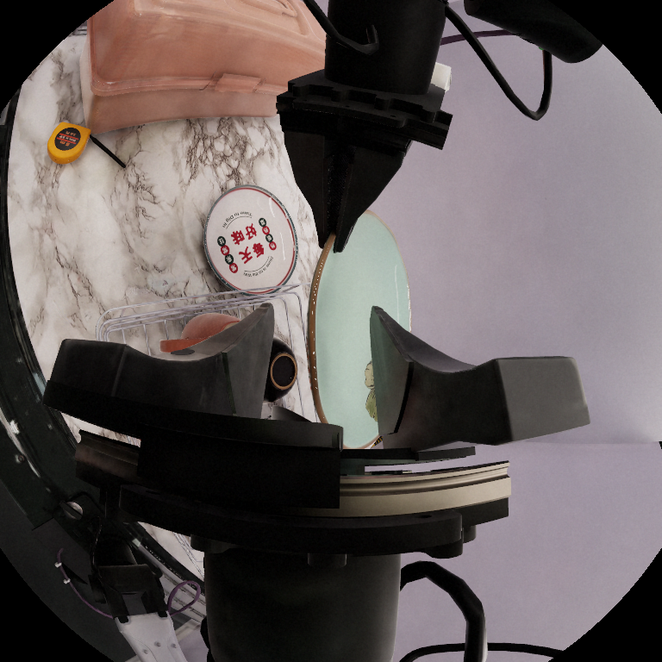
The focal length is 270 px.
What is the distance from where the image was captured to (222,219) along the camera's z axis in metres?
0.393

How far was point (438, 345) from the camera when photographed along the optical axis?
2.255ft

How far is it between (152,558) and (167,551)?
33 mm

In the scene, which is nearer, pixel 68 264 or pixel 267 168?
pixel 68 264

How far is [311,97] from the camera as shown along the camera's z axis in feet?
0.301

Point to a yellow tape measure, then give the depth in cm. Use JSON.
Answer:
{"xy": [97, 142], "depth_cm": 21.3}

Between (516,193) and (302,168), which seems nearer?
(302,168)

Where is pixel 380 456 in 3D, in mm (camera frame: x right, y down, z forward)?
(15, 39, 77)

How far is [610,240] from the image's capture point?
0.336 meters

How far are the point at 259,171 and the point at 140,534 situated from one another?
66.2cm

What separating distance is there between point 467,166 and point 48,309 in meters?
0.781

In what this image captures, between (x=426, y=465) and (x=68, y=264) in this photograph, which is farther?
(x=426, y=465)

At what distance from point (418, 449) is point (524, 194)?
62.3 centimetres

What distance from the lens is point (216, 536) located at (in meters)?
0.025

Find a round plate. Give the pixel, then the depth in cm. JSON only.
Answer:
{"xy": [259, 253], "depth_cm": 45.6}

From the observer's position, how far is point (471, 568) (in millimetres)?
344

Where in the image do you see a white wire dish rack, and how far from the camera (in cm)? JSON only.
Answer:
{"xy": [140, 324], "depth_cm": 28.5}

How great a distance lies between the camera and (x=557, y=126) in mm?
313

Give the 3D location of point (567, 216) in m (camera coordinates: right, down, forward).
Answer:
(0.502, -0.242, 0.387)

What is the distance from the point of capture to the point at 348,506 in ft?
0.108
